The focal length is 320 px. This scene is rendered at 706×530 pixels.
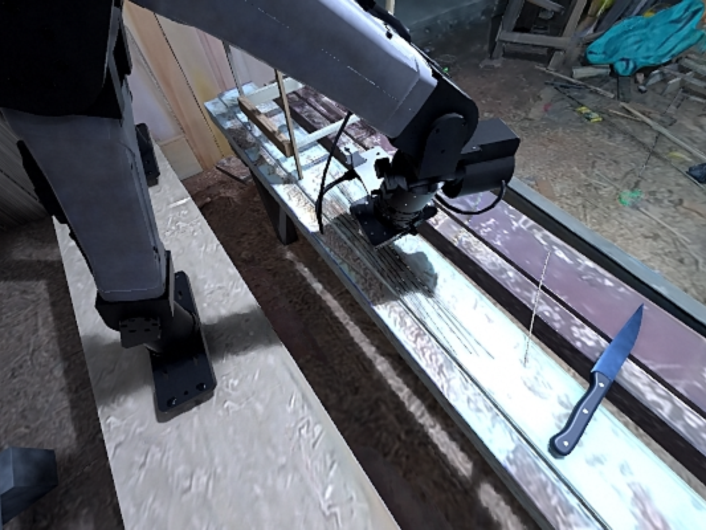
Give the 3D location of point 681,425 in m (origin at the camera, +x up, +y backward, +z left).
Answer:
(-0.181, -0.366, -0.368)

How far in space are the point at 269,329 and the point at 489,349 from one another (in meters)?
0.302

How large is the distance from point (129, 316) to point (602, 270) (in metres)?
0.603

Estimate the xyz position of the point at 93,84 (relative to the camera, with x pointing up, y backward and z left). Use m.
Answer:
(0.089, -0.156, 0.128)

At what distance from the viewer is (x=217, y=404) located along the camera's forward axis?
41.3 cm

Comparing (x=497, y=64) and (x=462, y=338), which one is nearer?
(x=462, y=338)

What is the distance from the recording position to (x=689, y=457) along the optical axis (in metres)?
0.368

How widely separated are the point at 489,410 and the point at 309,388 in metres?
0.222

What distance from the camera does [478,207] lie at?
546 millimetres

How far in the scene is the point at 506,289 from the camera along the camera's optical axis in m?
0.472

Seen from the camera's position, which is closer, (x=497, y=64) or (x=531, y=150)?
(x=531, y=150)

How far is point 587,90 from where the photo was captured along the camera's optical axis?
1.719 metres

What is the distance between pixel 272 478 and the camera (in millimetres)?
366

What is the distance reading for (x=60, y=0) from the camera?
0.427 ft

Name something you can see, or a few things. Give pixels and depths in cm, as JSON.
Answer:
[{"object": "black handled knife", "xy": [571, 436], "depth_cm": 34.9}]

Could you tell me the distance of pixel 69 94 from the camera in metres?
0.156

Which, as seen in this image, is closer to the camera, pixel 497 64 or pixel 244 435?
pixel 244 435

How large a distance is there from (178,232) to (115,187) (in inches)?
15.20
